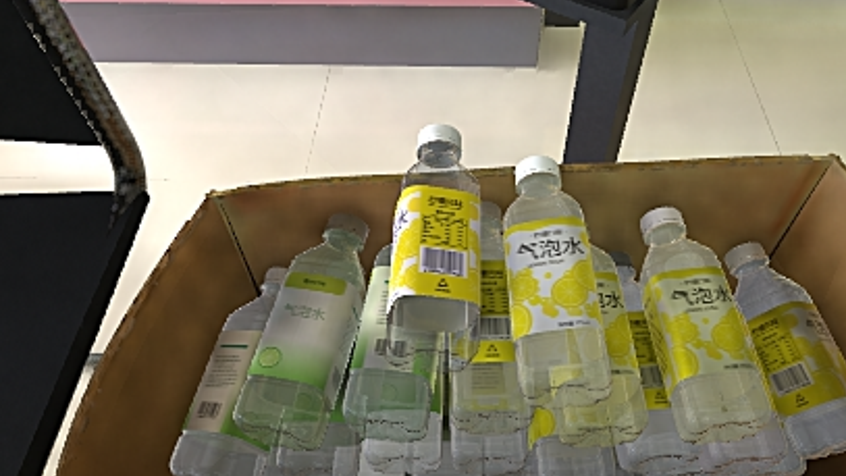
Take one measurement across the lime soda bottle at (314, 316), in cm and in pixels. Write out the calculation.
Physical size ≈ 16.9 cm
Endpoints: (272, 444), (348, 214)
Size in the image = √((348 − 272)² + (444 − 214)²) = 242 px
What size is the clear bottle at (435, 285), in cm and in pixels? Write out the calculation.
Physical size ≈ 15.7 cm
Endpoints: (430, 371), (444, 141)
Size in the image = √((444 − 430)² + (371 − 141)²) = 230 px
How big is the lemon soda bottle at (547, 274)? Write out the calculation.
Physical size ≈ 16.7 cm
Endpoints: (529, 158), (568, 405)
Size in the image = √((568 − 529)² + (405 − 158)²) = 250 px
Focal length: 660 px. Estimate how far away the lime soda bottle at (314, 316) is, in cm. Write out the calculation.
Distance = focal length × physical size ÷ size in the image = 660 × 16.9 ÷ 242 = 46.1 cm
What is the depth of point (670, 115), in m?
1.183
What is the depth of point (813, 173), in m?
0.492
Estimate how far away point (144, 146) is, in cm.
114.3
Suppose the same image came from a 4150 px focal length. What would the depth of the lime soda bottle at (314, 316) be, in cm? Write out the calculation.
Distance = focal length × physical size ÷ size in the image = 4150 × 16.9 ÷ 242 = 289.8 cm
